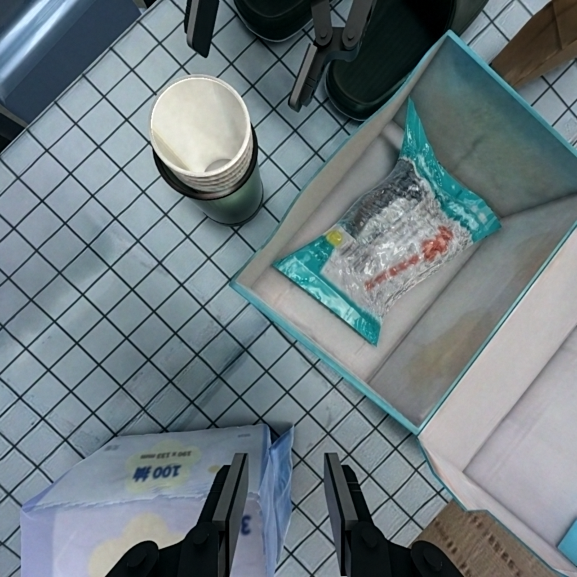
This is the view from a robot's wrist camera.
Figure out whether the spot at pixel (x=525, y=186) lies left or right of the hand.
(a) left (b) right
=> b
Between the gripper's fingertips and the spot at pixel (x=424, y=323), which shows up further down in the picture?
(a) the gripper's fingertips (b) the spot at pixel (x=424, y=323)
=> a
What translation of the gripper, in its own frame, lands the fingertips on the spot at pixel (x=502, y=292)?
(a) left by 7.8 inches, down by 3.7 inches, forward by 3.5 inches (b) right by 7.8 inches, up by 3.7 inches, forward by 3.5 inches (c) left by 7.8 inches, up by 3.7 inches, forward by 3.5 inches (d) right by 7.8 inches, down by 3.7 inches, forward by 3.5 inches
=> b
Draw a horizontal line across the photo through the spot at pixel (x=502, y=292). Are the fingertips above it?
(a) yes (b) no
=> b
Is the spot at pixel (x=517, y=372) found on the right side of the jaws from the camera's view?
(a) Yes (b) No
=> a
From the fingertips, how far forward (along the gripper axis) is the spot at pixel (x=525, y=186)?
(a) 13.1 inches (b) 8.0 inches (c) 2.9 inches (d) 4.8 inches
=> d
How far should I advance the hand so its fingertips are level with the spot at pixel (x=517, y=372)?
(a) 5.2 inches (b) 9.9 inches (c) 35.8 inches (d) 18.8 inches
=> a
